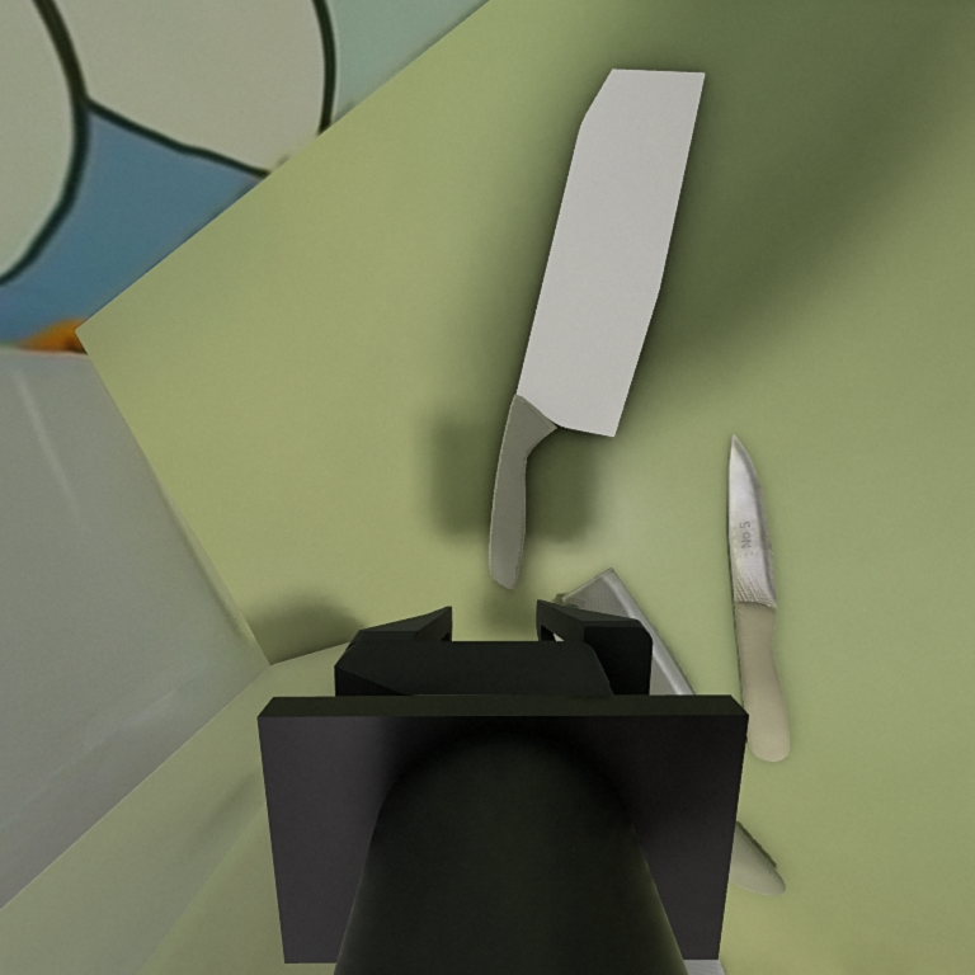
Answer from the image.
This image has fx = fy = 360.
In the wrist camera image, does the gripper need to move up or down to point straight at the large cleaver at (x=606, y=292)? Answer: up
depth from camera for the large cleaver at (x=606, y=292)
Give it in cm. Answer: 20.6 cm
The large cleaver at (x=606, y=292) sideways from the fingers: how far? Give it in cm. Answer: right: 6.5 cm
